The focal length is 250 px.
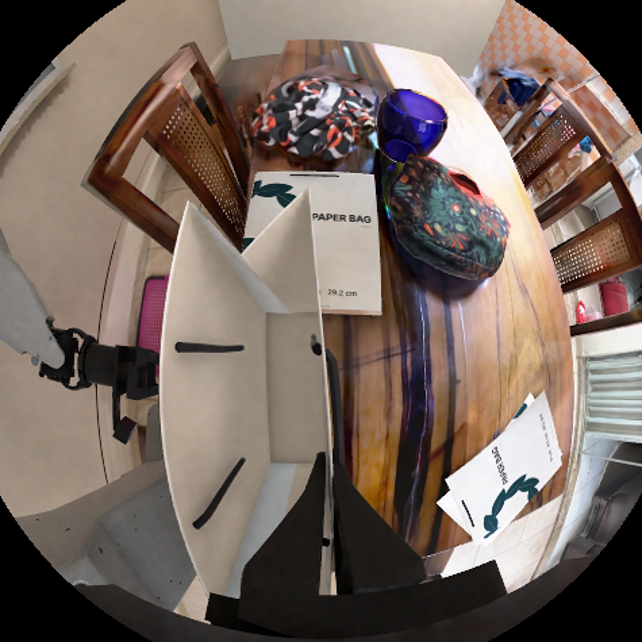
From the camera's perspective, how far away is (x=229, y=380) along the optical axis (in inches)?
7.92

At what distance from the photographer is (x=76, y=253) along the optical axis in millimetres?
700

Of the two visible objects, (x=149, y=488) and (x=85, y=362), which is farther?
(x=149, y=488)

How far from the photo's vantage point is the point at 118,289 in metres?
1.022

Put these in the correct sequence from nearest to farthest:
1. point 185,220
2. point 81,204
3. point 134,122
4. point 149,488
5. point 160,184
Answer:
point 185,220 < point 134,122 < point 149,488 < point 81,204 < point 160,184

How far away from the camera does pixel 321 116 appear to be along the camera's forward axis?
42.8 centimetres

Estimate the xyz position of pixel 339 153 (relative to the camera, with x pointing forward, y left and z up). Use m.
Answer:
(0.446, -0.040, 0.347)

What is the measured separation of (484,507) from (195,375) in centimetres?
57.4

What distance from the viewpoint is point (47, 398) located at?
53.3cm

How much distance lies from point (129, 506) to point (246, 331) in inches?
12.34

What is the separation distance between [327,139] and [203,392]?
0.510m

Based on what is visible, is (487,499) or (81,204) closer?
(487,499)

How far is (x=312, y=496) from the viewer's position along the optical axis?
0.255ft

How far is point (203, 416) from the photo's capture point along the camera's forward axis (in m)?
0.140

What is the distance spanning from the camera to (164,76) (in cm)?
19.6

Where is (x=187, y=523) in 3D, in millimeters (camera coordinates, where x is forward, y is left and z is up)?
(86, 67, -102)

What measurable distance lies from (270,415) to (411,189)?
1.453ft
